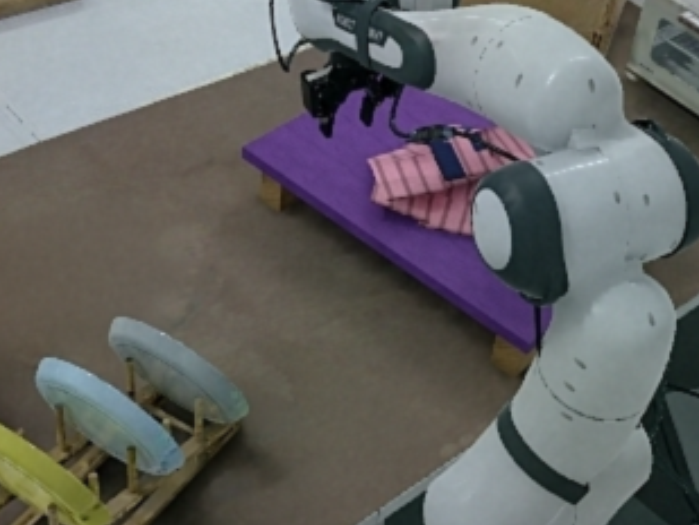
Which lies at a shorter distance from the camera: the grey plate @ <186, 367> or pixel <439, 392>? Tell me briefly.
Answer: The grey plate @ <186, 367>.
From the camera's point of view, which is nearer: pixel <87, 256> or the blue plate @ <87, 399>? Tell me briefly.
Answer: It's the blue plate @ <87, 399>.
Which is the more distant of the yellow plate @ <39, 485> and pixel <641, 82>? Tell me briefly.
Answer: pixel <641, 82>
